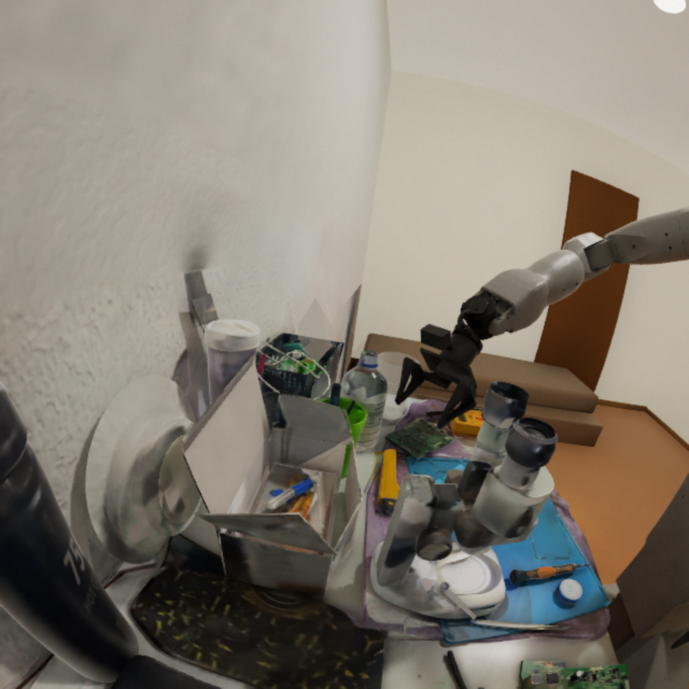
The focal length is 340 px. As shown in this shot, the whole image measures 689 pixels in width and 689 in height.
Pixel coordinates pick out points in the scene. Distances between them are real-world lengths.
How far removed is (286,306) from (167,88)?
0.580m

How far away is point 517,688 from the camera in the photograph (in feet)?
0.562

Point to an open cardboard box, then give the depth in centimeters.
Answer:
[227,475], 29.3 centimeters

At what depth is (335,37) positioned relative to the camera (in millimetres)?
639

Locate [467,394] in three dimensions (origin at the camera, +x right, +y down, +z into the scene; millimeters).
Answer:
(191, 78, 503)

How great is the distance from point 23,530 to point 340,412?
347 millimetres

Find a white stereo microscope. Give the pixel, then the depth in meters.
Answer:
(496, 500), 0.213 meters

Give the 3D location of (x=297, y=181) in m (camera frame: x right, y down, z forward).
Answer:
(-0.100, -0.349, 0.670)

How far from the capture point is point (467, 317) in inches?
22.76

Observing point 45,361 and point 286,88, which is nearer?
point 45,361

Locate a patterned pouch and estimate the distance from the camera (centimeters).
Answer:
[187, 619], 22.0 centimeters

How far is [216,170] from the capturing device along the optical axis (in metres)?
0.359

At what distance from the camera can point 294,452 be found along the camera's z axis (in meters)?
0.435

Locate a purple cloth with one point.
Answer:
(375, 525)

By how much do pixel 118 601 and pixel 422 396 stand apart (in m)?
2.120

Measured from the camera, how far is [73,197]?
173 millimetres

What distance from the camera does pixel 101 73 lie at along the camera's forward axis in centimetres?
14.8

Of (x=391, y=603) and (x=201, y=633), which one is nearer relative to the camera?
(x=201, y=633)

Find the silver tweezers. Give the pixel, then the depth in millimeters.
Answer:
[488,623], 243 millimeters

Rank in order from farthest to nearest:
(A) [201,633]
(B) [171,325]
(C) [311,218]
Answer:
(C) [311,218]
(B) [171,325]
(A) [201,633]

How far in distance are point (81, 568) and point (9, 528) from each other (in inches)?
2.88

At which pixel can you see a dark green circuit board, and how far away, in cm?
[415,446], 55.8 cm

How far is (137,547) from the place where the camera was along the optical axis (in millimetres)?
250
